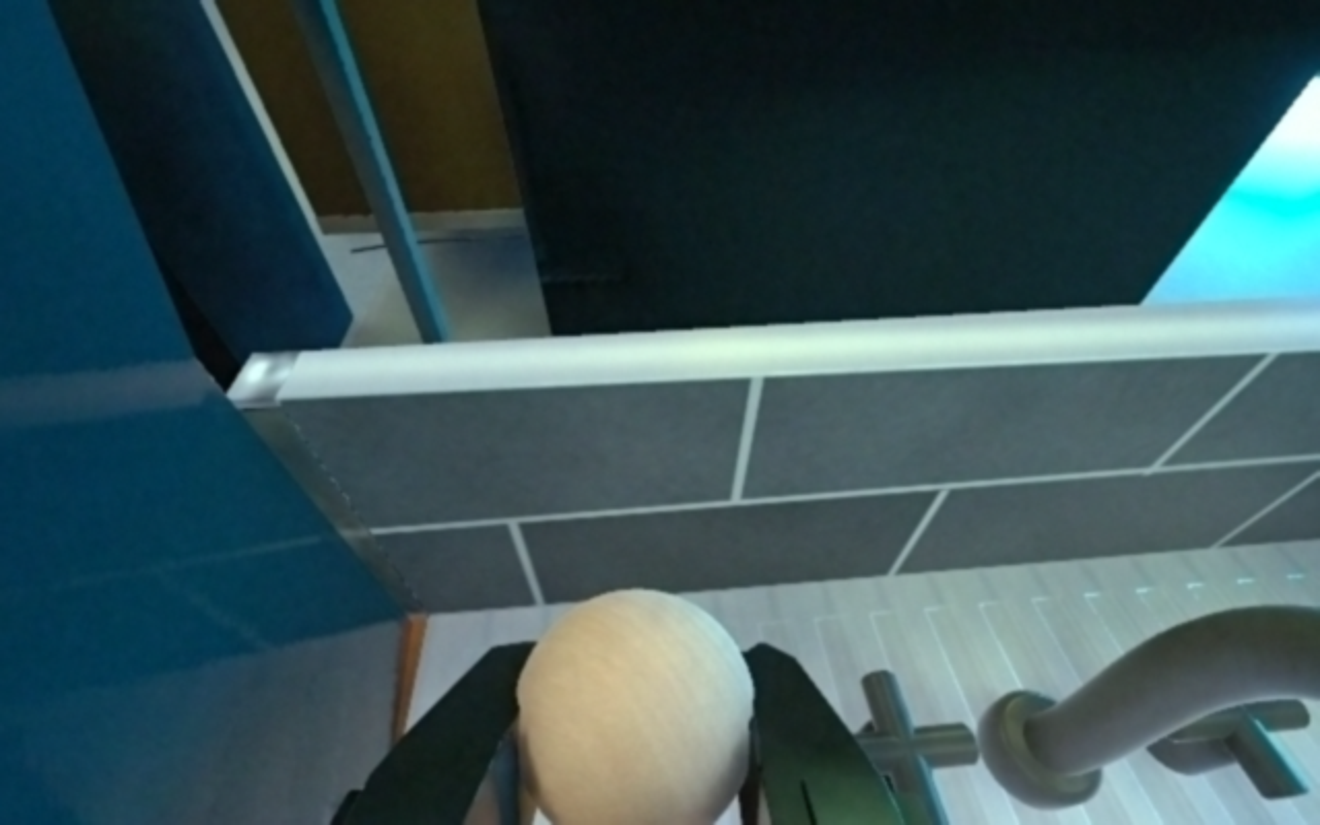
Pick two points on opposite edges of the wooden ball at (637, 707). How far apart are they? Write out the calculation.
Actual span ≈ 3.7 cm
Edge pixels: (519, 707), (752, 707)
Span in pixels = 752 - 519 = 233 px
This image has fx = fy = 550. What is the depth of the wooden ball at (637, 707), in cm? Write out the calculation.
Distance = focal length * actual span / span in pixels = 550 * 3.7 / 233 = 8.7 cm
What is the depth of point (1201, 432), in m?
0.14
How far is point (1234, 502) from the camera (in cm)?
16.9
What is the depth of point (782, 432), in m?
0.13
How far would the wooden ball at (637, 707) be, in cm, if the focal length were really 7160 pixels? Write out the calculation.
Distance = focal length * actual span / span in pixels = 7160 * 3.7 / 233 = 113.7 cm
